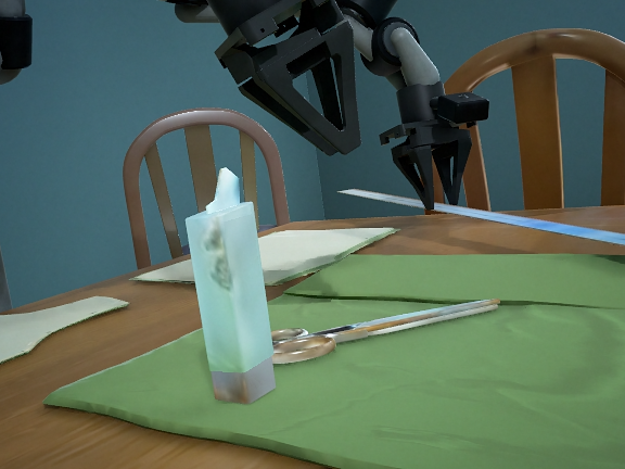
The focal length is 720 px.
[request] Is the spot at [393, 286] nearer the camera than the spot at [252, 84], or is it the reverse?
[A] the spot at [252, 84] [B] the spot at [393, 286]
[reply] [A]
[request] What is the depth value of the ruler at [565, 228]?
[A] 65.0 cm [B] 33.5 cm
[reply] [A]
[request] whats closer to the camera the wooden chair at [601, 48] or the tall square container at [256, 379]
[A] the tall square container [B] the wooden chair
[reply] [A]
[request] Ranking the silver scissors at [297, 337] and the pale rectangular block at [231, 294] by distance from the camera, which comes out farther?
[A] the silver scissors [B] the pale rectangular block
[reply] [A]
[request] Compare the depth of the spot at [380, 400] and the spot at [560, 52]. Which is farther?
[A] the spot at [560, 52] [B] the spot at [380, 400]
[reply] [A]
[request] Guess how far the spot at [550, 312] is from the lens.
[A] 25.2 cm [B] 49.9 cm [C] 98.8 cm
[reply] [B]
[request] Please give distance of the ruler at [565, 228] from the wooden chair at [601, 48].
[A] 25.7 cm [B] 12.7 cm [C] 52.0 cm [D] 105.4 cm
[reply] [C]
